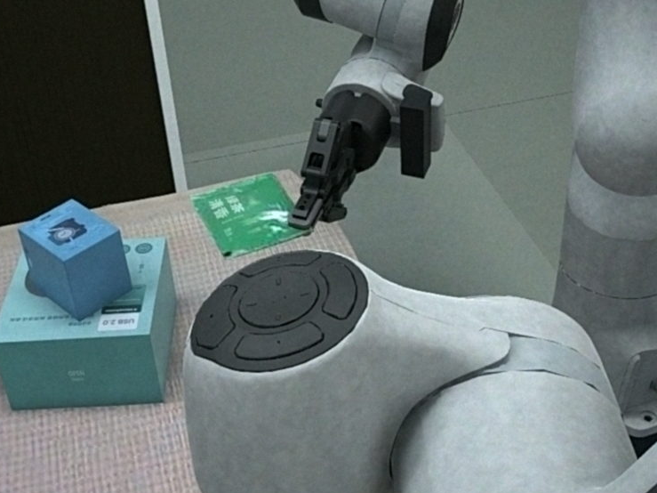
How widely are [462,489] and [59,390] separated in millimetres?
758

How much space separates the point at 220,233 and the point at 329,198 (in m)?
0.114

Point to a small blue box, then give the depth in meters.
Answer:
(79, 273), 0.991 meters

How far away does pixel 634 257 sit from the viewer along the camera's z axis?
90.3 cm

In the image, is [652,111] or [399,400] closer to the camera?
[399,400]

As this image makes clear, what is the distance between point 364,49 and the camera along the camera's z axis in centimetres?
109.4

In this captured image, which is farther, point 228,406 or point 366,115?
point 366,115

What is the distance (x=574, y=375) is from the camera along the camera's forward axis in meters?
0.398

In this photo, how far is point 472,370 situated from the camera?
1.290 ft

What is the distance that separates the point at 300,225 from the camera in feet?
3.116

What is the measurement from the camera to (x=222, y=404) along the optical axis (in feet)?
1.227

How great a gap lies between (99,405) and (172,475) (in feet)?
0.427

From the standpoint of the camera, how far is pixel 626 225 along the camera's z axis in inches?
35.03

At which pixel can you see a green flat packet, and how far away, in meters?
(238, 214), 0.965 meters

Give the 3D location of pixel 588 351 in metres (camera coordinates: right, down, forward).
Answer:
(0.107, 0.043, 0.422)

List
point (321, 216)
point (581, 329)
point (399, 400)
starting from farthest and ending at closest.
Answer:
point (321, 216) > point (581, 329) > point (399, 400)

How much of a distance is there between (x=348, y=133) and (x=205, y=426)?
0.650 metres

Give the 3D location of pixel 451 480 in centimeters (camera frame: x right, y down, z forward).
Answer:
(4.3, 8.3, 36.3)

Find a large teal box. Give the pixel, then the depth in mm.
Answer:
(55, 365), 1018 mm

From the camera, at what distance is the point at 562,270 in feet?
3.188
